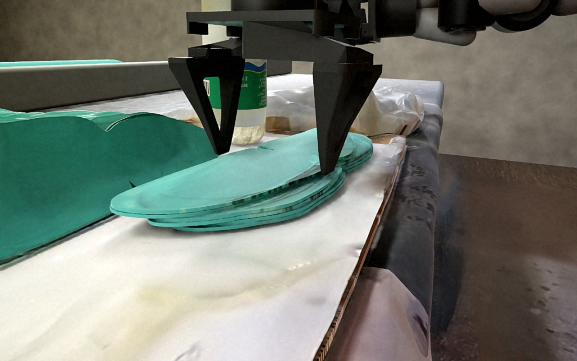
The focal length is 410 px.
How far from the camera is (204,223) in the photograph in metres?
0.214

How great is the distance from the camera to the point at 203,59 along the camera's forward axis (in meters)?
0.288

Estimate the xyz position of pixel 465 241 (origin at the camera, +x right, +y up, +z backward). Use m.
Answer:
(0.860, -0.296, -1.969)

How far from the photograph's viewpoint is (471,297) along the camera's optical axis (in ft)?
5.004

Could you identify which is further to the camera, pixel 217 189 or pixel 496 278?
pixel 496 278

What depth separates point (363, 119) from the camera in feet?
1.562

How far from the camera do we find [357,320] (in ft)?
0.541

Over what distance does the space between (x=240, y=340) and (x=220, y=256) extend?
0.200ft

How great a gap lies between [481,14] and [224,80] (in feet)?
0.918

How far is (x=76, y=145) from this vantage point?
248 mm

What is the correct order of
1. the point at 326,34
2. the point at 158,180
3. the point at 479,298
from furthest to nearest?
the point at 479,298 → the point at 158,180 → the point at 326,34

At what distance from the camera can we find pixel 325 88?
9.15 inches

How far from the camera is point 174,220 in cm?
21.1

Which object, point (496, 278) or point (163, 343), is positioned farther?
point (496, 278)

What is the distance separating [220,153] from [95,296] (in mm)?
170

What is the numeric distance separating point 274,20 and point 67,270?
17.0 cm

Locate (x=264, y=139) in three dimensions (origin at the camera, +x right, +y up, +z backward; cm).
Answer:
(-2.7, 4.6, -45.5)

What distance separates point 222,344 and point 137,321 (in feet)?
0.113

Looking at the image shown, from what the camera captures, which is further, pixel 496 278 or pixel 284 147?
pixel 496 278

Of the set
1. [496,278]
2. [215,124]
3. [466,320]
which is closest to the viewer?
[215,124]

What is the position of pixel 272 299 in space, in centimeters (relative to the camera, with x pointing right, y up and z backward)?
(-0.6, -4.8, -16.4)

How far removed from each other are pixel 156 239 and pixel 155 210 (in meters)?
0.017

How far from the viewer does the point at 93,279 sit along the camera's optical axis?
0.179m
